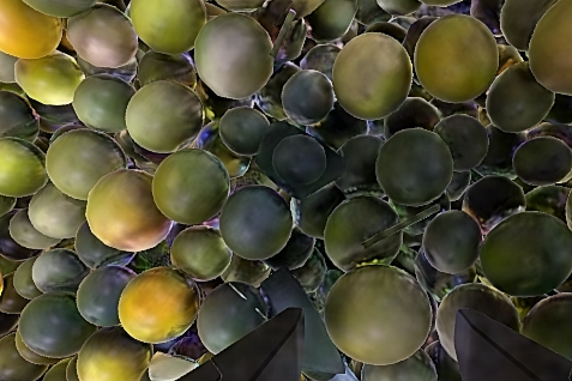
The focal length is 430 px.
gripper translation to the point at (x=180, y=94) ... Left: 5.5 centimetres, then up: 5.8 centimetres, then forward: 2.7 centimetres.
